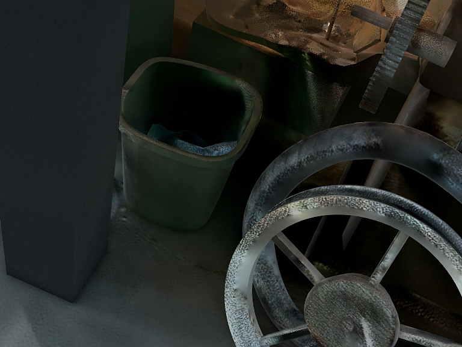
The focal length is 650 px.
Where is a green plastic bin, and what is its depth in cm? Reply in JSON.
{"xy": [200, 134], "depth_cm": 144.7}
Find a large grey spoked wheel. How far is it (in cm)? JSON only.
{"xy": [344, 299], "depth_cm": 104.8}
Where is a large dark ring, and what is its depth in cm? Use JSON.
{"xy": [417, 155], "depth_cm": 96.4}
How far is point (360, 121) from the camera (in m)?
1.73
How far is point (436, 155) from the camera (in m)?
0.95
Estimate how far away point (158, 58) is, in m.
1.33
